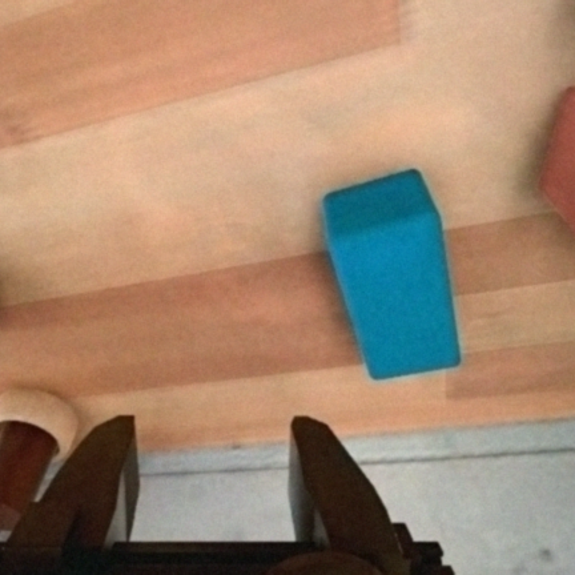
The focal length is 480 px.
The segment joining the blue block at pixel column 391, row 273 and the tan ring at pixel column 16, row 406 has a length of 176 millimetres.
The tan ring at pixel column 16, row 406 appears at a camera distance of 219 millimetres.
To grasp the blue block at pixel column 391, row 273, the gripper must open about 29 millimetres.
